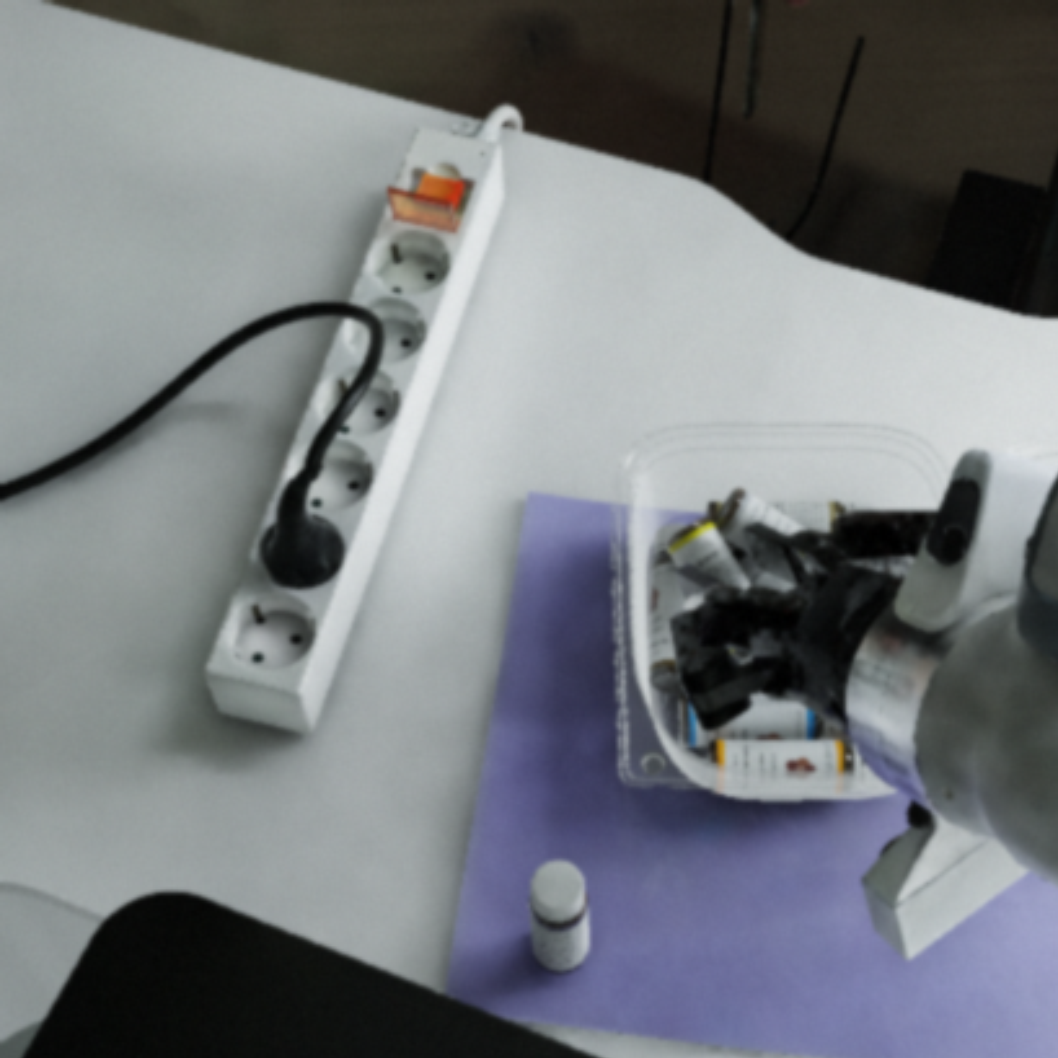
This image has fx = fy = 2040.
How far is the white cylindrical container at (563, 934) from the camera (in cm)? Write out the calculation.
Actual size ≈ 2.2 cm
Endpoints: (533, 937), (586, 932)
Apparent size = √((586 − 533)² + (937 − 932)²) = 53 px
Depth = focal length × actual size ÷ apparent size = 2040 × 2.2 ÷ 53 = 84.7 cm
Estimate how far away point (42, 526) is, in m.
0.97
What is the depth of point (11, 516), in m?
0.97
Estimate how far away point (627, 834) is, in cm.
90.4
